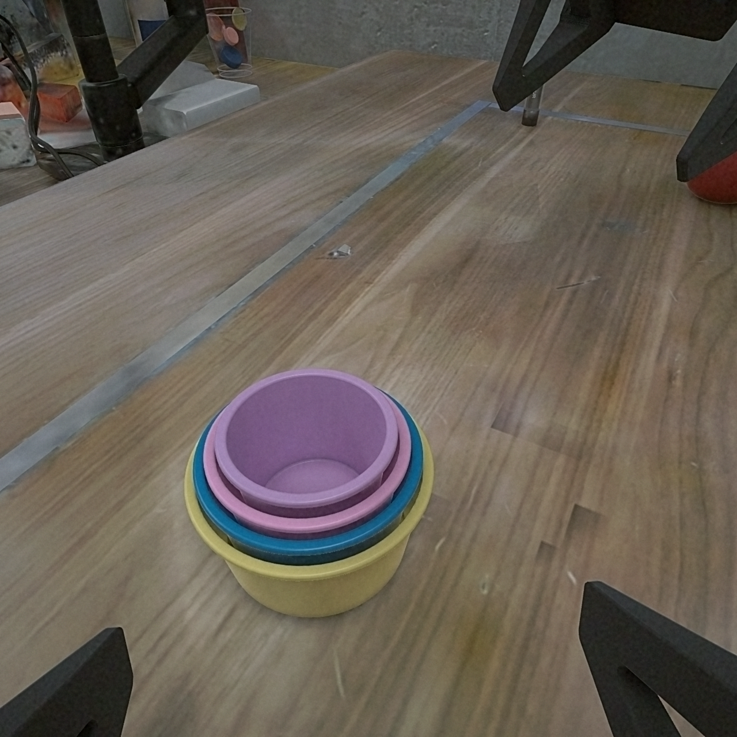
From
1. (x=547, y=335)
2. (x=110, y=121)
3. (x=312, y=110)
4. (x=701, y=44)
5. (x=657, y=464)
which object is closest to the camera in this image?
(x=657, y=464)

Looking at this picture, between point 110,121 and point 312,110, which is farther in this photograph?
point 312,110

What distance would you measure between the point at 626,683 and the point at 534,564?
0.427 feet

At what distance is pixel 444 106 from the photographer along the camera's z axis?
689 mm

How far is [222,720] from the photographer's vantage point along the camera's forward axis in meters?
0.18

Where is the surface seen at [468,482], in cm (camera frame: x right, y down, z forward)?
(4.6, 5.2, 25.1)

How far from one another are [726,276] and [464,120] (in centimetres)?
37.6

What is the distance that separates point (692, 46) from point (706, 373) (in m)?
0.68

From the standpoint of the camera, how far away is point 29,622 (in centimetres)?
20.3

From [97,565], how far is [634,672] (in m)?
0.20

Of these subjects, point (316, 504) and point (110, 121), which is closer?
point (316, 504)

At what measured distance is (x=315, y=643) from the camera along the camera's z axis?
7.77 inches

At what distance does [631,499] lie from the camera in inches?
9.62

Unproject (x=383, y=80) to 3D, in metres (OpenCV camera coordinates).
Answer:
(0.021, -0.415, 0.785)

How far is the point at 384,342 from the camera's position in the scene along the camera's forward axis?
32.9 cm

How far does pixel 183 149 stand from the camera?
22.59 inches

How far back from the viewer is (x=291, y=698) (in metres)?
0.18
